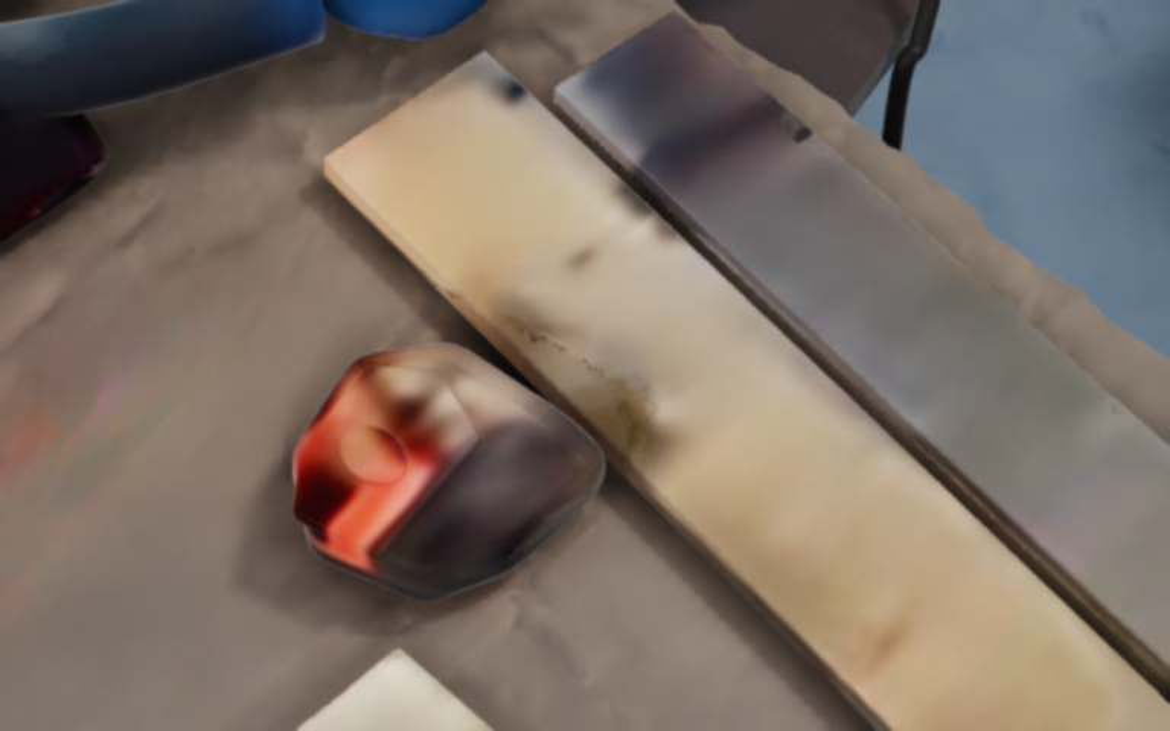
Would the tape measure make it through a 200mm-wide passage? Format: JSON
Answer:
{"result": true}
